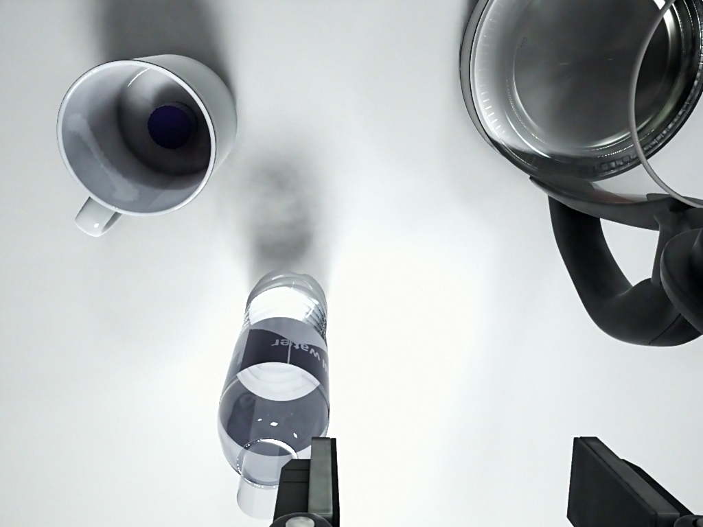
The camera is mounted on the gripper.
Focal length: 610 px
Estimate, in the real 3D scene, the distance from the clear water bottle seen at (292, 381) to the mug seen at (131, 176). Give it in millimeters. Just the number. 187
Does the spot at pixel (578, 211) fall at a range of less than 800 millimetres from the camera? Yes.
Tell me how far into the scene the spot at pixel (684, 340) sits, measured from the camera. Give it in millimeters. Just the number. 286
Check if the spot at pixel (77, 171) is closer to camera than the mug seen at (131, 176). Yes.
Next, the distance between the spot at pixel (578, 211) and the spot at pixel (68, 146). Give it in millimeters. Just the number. 312
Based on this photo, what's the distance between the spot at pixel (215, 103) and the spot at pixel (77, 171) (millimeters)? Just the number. 88
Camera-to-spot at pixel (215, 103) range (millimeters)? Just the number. 368
